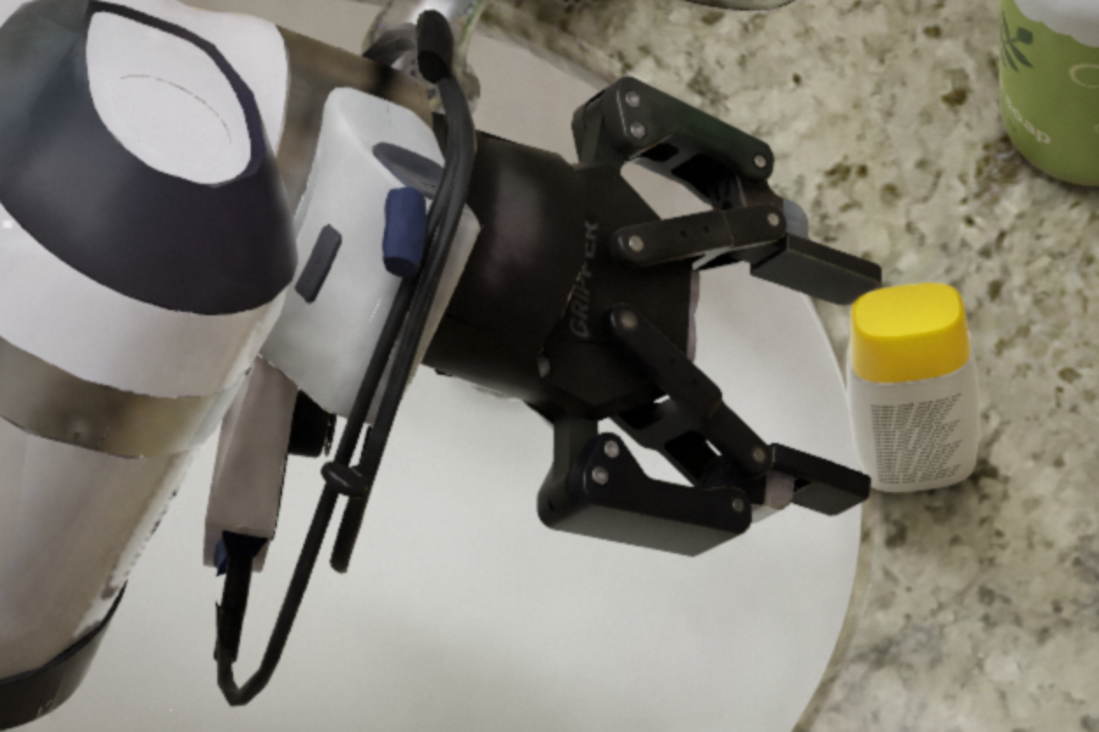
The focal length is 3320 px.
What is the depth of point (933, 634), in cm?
106.6
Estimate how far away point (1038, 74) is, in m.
1.080
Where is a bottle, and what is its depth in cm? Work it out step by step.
Location: (940, 428)
Opposite edges: (850, 420), (979, 407)
Span in pixels = sqrt((979 - 850)^2 + (420 - 407)^2) = 130 px
Physical span: about 4.1 cm
Distance = focal length * physical span / span in pixels = 3320 * 4.1 / 130 = 104.7 cm
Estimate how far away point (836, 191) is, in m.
1.144
